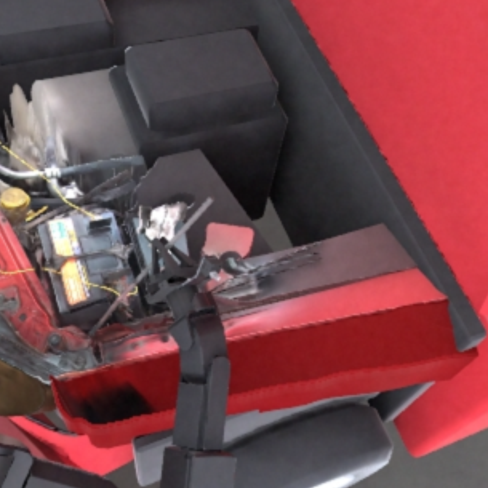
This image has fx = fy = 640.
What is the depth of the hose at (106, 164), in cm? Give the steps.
Real size ≈ 21.1 cm
Edges: (59, 173), (143, 158)
Size in the image = √((143 - 59)² + (173 - 158)²) = 85 px
Depth = focal length × real size / size in the image = 640 × 21.1 / 85 = 158.9 cm
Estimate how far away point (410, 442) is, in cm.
188.4
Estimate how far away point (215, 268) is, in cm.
100.2
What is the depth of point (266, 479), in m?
1.538
